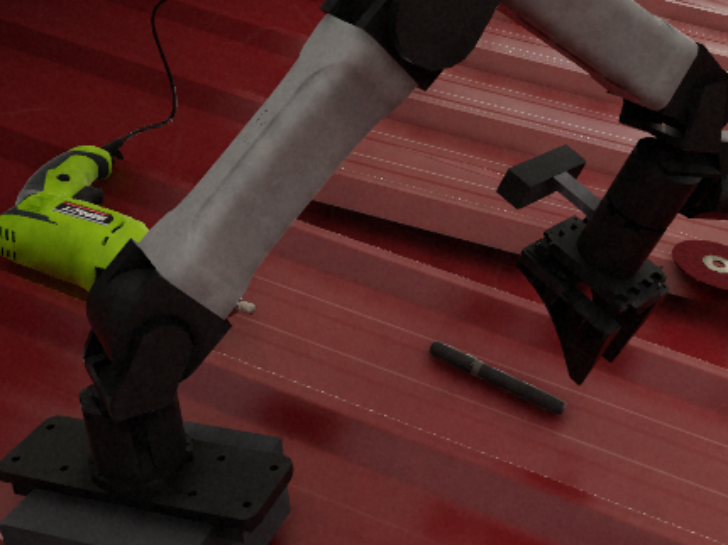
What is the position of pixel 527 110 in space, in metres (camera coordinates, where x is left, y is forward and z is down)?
(-0.233, 1.558, -0.231)

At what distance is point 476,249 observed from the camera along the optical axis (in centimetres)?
124.7

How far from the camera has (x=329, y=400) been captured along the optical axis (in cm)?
92.2

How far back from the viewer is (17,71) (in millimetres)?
1444

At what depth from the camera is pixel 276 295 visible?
1094 millimetres

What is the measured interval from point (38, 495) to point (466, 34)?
41.9 cm

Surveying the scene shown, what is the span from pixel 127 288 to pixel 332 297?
0.44m

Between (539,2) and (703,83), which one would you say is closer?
(539,2)

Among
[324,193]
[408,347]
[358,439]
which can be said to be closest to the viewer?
[358,439]

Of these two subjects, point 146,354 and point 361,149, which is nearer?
point 146,354

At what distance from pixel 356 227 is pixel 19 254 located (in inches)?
14.90

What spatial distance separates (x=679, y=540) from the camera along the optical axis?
0.84 meters

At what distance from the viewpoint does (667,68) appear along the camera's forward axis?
0.78 meters

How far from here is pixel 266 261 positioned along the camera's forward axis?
1147mm

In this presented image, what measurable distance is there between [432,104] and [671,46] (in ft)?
2.26

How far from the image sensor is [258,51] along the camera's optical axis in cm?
165.3

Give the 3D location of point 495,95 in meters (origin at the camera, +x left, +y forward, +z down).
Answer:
(-0.191, 1.588, -0.257)
